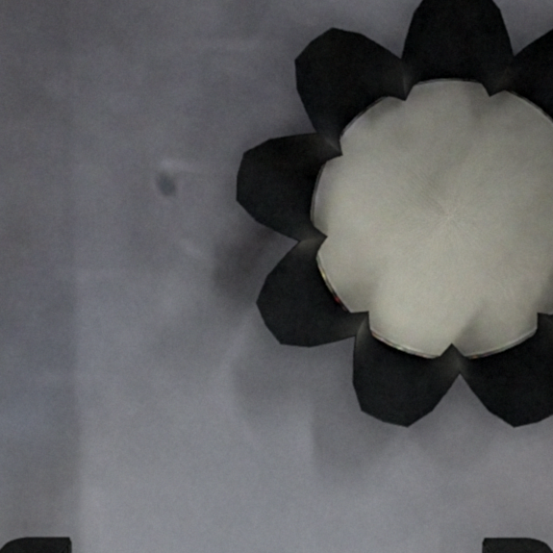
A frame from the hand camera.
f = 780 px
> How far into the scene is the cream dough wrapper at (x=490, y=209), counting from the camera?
~0.126 metres
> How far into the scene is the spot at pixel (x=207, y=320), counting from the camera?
~0.142 metres
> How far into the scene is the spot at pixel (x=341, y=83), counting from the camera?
~0.126 metres
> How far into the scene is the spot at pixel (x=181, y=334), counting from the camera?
~0.143 metres
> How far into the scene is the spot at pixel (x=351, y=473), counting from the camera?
~0.142 metres
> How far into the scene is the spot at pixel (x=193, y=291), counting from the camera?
~0.142 metres
